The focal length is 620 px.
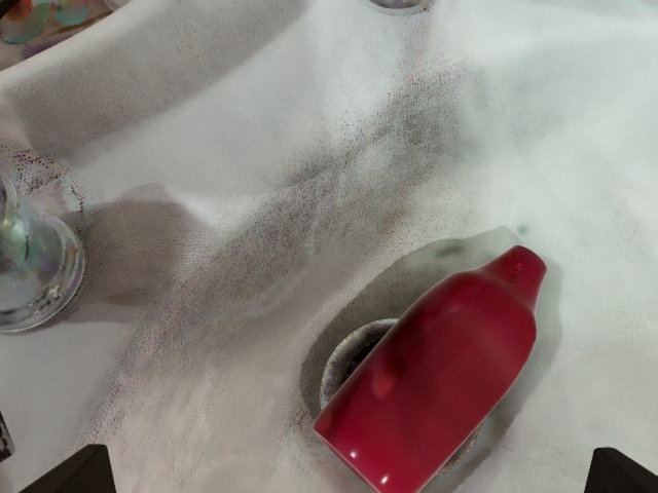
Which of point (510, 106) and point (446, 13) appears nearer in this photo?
point (446, 13)

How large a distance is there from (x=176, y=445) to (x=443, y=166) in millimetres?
226

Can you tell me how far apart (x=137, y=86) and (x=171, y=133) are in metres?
0.03

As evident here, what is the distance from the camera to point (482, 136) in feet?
1.22

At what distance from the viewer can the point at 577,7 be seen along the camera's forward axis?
1.045 ft

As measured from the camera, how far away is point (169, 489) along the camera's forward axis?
33.6 cm

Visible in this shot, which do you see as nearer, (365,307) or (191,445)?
(191,445)

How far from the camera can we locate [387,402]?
0.37 metres

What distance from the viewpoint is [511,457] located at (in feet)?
1.31

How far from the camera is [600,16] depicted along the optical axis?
316 mm

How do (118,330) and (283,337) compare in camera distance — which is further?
(283,337)

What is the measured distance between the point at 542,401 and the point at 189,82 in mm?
298

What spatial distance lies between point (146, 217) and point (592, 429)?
305 mm

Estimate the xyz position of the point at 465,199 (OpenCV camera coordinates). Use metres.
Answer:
(0.093, -0.032, 0.427)

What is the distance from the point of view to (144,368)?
0.27 metres

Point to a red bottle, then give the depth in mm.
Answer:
(425,410), 361 mm

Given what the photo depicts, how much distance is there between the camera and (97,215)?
0.894 ft

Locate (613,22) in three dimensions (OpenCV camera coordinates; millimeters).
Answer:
(144, -113, 315)
